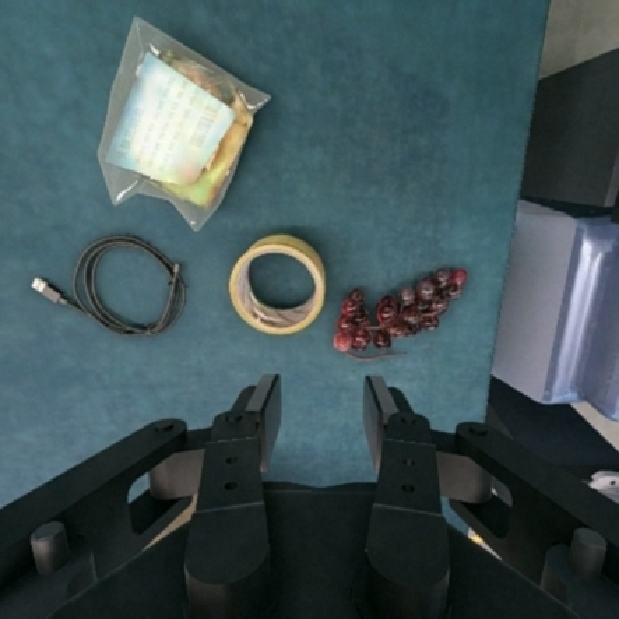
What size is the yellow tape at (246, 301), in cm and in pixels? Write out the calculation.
Physical size ≈ 9.9 cm
Opposite edges: (276, 234), (276, 333)
Size in the image = 333 − 234 = 99 px
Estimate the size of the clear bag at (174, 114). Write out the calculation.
Physical size ≈ 12.5 cm
Opposite edges: (137, 192), (202, 57)
Size in the image = √((202 − 137)² + (192 − 57)²) = 150 px
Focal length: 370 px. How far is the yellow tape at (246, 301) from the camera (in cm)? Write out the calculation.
Distance = focal length × physical size / size in the image = 370 × 9.9 / 99 = 37.0 cm
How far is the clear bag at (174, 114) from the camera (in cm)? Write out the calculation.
Distance = focal length × physical size / size in the image = 370 × 12.5 / 150 = 30.8 cm
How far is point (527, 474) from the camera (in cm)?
8.6
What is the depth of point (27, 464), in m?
0.522
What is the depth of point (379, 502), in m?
0.068
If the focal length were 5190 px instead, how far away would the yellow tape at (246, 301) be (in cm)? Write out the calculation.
Distance = focal length × physical size / size in the image = 5190 × 9.9 / 99 = 519.0 cm
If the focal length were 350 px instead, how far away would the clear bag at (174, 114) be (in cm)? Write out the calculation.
Distance = focal length × physical size / size in the image = 350 × 12.5 / 150 = 29.2 cm
